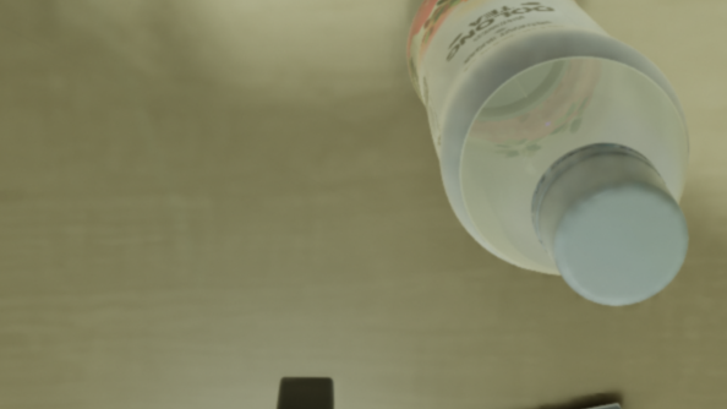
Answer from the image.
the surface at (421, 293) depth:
0.47 m
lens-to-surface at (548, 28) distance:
0.30 m
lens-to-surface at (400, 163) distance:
0.45 m
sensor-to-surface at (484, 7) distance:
0.35 m
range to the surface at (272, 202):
0.46 m
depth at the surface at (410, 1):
0.43 m
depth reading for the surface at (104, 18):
0.43 m
